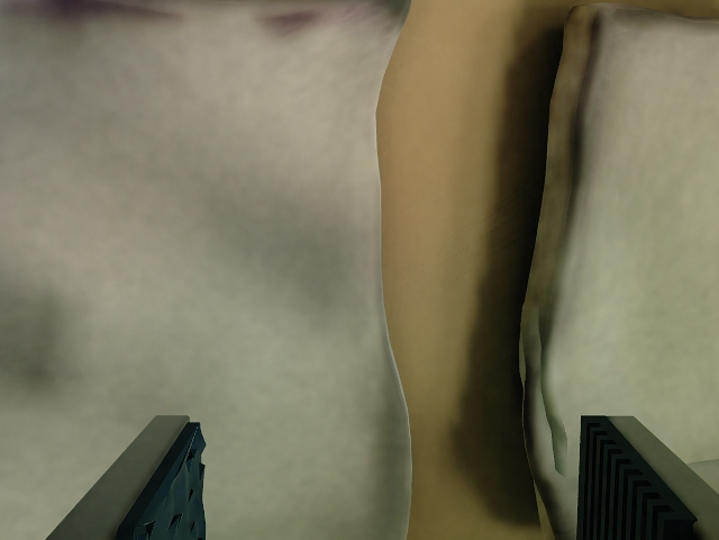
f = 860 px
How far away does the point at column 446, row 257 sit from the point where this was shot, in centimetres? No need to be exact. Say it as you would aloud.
twenty centimetres

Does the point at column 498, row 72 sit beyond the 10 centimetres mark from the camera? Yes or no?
yes

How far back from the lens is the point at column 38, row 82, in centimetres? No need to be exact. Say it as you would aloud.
fifteen centimetres

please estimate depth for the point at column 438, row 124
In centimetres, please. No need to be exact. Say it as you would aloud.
nineteen centimetres

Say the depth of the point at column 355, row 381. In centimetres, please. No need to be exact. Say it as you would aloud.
nineteen centimetres

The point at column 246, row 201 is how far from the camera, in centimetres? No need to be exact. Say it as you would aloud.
seventeen centimetres

